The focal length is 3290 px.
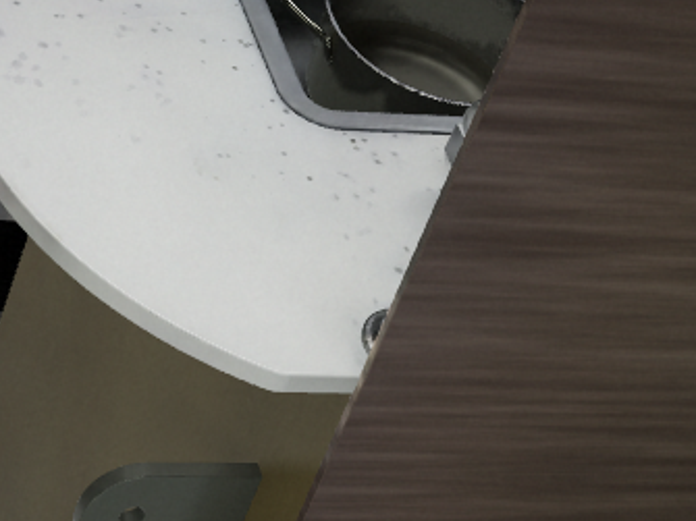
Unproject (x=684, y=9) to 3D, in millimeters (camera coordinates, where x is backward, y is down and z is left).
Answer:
(-1377, -105, -141)

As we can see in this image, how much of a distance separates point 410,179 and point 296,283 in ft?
0.371

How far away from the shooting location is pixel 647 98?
140.9 cm

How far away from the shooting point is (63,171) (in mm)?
1533

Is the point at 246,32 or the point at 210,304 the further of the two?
the point at 246,32

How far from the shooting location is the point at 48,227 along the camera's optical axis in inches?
59.06

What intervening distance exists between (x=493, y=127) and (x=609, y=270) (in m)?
0.120

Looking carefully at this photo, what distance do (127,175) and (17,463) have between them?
1.418 feet

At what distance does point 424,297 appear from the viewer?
1460 millimetres

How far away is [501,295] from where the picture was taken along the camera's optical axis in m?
1.473

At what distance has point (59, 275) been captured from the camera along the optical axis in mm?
1879

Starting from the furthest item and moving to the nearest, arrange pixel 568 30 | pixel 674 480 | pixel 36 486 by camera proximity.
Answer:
pixel 36 486
pixel 674 480
pixel 568 30

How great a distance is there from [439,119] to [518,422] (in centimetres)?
18.7

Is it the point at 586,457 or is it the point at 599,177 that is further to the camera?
the point at 586,457

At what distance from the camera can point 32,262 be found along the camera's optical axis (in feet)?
6.311

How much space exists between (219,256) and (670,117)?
23.1 cm

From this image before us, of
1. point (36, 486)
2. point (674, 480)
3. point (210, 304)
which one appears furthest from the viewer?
point (36, 486)

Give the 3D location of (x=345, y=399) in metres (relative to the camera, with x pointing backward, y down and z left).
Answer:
(-1.511, 0.064, 0.001)

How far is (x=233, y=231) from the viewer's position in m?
1.539

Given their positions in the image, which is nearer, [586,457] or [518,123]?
[518,123]

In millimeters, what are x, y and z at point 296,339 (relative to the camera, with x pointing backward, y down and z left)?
(-1497, 36, 24)

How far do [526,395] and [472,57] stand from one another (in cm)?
32.0

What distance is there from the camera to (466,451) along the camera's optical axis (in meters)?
1.545
